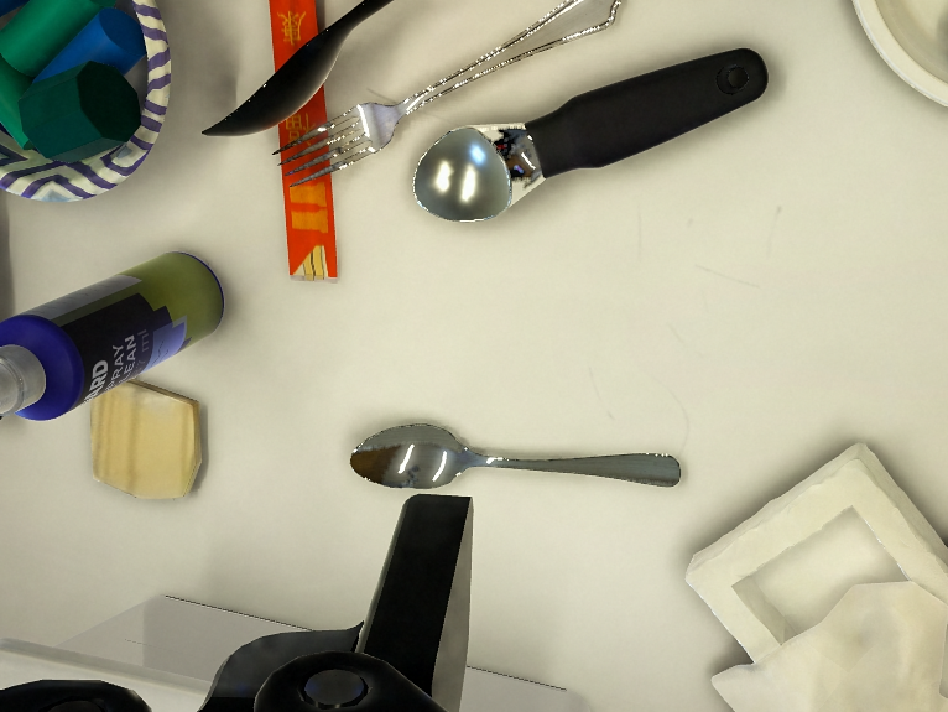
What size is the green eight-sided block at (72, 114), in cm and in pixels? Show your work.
Real size ~ 5.6 cm
Opposite edges: (25, 134), (135, 90)
Size in the image = sqrt((135 - 25)**2 + (134 - 90)**2) = 118 px
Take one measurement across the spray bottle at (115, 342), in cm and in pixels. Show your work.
Real size ~ 5.0 cm
Opposite edges: (91, 284), (130, 378)
Size in the image = sqrt((130 - 91)**2 + (378 - 284)**2) = 102 px
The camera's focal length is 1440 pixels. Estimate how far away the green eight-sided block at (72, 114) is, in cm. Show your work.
Distance from the camera = focal length * real size / size in the image = 1440 * 5.6 / 118 = 68.3 cm
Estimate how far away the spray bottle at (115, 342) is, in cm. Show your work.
Distance from the camera = focal length * real size / size in the image = 1440 * 5.0 / 102 = 70.6 cm
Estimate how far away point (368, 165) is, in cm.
73.8
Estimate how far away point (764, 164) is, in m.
0.691
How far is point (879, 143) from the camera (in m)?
0.676
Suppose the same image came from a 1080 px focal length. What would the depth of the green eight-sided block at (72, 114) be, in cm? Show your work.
Distance from the camera = focal length * real size / size in the image = 1080 * 5.6 / 118 = 51.3 cm
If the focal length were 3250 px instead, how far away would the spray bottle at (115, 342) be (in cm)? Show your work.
Distance from the camera = focal length * real size / size in the image = 3250 * 5.0 / 102 = 159.3 cm
